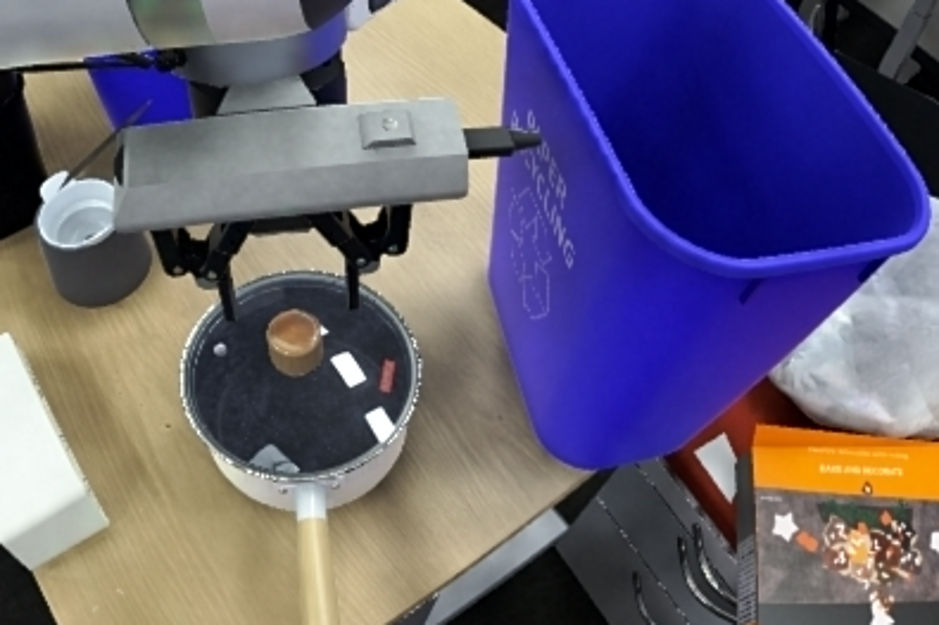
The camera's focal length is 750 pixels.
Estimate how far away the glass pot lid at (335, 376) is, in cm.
52.7
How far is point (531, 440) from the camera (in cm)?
58.5
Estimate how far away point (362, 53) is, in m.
0.868
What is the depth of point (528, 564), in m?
1.229
